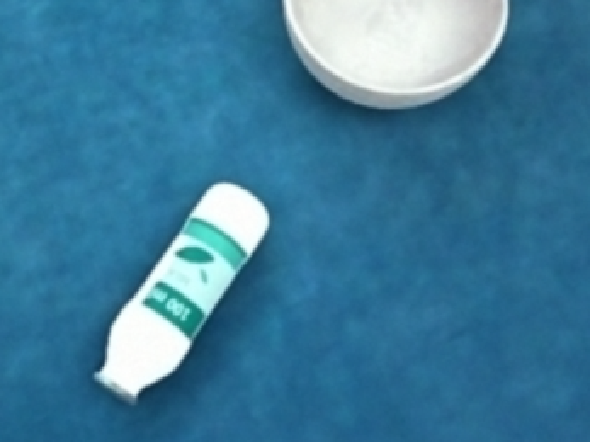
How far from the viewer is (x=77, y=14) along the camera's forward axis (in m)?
0.519

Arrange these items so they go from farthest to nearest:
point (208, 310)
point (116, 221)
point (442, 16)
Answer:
point (442, 16) > point (116, 221) > point (208, 310)

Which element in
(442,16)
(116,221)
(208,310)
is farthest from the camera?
(442,16)

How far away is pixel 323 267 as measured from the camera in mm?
480

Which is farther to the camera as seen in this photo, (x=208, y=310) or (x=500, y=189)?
(x=500, y=189)

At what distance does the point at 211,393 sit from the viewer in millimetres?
453

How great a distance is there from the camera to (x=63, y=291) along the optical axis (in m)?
0.463

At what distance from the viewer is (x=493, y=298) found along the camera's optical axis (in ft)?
1.585

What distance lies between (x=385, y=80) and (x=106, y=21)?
0.168 meters

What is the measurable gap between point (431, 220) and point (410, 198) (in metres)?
0.016

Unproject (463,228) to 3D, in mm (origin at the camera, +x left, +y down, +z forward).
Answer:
(-91, 4, 495)

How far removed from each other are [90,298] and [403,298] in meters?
0.164

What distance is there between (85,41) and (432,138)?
20.9cm

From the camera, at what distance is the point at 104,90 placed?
1.652 feet

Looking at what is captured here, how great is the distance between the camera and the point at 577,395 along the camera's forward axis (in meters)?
0.470

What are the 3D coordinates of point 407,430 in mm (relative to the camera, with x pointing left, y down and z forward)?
(-55, 104, 456)

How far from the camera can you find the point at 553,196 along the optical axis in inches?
19.92

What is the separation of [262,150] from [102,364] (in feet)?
0.478

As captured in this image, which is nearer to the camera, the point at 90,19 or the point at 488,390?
the point at 488,390

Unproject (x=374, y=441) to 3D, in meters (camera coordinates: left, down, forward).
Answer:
(-0.039, 0.108, 0.453)

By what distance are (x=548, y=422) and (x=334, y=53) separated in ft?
0.742

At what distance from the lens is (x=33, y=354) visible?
0.451 meters
